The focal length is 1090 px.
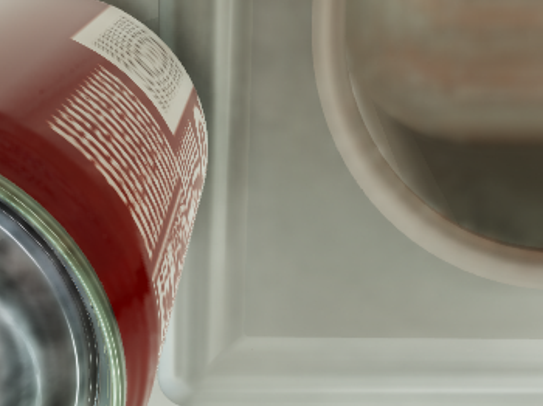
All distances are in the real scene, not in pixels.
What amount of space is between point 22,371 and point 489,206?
15.3 centimetres

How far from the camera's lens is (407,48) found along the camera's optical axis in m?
0.313

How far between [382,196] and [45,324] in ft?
0.372

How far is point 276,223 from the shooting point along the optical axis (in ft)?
0.714

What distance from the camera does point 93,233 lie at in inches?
4.49

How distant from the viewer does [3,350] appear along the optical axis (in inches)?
4.48

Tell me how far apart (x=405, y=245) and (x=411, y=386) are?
3.1 cm

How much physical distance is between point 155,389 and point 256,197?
0.156 ft

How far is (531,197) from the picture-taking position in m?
0.257

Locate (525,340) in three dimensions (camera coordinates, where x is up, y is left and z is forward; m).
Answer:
(-0.029, -0.054, 0.227)

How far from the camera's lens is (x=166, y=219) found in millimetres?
141

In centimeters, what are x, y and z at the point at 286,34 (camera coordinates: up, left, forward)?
(3.2, -0.3, 20.6)

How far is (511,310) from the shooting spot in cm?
22.5

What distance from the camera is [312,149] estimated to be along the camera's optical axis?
21.3 cm

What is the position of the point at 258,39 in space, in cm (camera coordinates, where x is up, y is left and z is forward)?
(3.1, 0.2, 20.6)

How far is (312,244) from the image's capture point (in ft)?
0.719

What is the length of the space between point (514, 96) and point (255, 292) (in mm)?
127
